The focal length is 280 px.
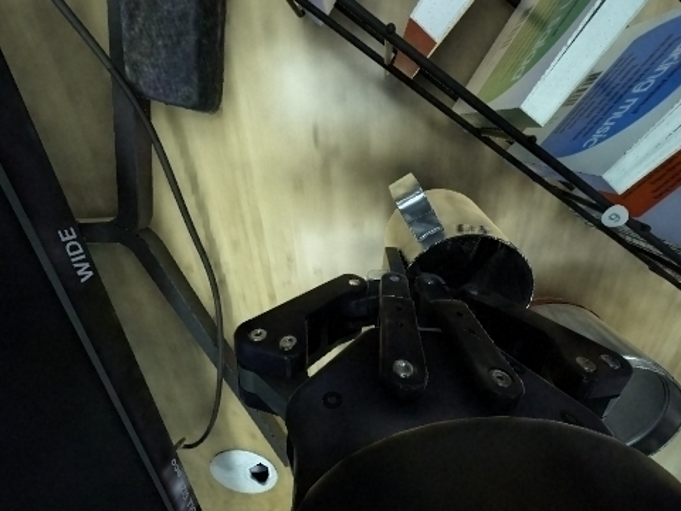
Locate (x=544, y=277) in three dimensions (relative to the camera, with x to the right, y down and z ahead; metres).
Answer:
(0.182, 0.019, 0.241)

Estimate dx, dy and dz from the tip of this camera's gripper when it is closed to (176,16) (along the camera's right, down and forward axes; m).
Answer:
(-0.129, -0.144, 0.000)

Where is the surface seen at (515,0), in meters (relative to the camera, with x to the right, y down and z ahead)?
(0.109, -0.157, 0.169)

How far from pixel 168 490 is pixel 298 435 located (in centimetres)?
30.1

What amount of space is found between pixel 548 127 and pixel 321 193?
0.162 metres

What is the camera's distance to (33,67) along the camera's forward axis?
220mm

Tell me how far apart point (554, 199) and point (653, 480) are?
0.235 metres

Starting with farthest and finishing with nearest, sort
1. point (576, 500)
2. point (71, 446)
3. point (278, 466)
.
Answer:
point (278, 466)
point (71, 446)
point (576, 500)

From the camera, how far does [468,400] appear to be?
72mm

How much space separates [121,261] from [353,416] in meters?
0.299

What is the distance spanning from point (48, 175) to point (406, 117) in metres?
0.226

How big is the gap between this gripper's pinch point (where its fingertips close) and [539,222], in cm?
14.4

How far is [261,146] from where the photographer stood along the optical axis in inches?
8.82

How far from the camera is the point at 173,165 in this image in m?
0.237

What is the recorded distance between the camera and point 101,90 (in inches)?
8.69

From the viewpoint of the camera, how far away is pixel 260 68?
20.3 cm

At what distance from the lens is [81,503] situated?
20.3 cm

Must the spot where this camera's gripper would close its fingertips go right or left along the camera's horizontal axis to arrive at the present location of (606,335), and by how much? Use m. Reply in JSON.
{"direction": "right", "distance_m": 0.158}

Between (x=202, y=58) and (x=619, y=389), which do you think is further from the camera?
(x=202, y=58)

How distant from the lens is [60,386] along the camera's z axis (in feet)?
0.613

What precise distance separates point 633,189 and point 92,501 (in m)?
0.416

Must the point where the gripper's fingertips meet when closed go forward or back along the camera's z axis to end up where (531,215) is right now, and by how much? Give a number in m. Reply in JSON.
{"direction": "forward", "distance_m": 0.051}

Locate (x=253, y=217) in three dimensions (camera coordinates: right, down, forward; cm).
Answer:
(-7.3, -3.2, 24.8)

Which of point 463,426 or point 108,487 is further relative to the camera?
point 108,487

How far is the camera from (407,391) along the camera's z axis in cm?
6.8

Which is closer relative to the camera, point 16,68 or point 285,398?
point 285,398

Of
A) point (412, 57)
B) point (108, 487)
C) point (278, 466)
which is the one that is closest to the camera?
point (412, 57)
